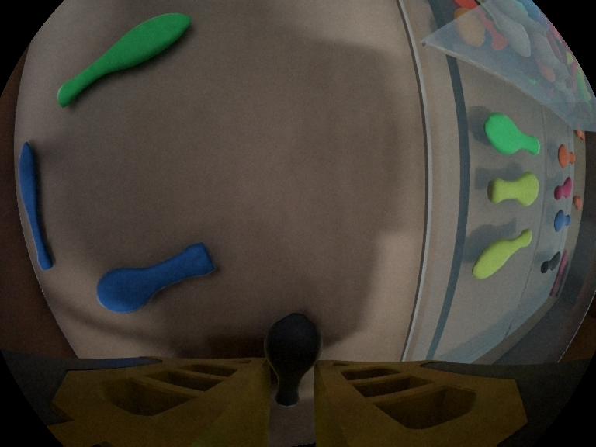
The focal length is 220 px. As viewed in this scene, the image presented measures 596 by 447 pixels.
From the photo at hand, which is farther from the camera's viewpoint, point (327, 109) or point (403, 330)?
point (403, 330)

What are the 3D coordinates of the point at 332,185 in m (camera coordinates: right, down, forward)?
(0.009, -0.010, 0.056)

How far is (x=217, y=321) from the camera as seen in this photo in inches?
2.40

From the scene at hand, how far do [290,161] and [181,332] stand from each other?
0.06 meters

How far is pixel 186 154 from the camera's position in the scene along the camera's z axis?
0.159 ft

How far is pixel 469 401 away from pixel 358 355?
0.07m

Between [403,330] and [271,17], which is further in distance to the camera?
[403,330]

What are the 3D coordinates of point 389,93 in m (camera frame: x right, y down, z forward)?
(0.025, -0.036, 0.051)

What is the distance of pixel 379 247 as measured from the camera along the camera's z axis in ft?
0.20

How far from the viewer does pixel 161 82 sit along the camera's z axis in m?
0.04

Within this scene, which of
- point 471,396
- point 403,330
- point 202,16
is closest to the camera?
point 471,396

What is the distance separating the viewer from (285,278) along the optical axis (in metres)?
0.06

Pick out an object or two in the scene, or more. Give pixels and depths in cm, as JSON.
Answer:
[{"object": "black balloon", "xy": [292, 344], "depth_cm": 4.8}, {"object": "green balloon", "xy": [158, 29], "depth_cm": 3.4}, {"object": "loose uninflated balloon", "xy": [47, 256], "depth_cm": 4.3}]

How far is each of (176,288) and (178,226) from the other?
19mm

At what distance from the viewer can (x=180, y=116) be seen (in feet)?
0.15

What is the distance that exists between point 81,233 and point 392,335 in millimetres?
116

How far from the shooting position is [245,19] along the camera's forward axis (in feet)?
0.13

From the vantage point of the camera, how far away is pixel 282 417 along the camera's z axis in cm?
8.0
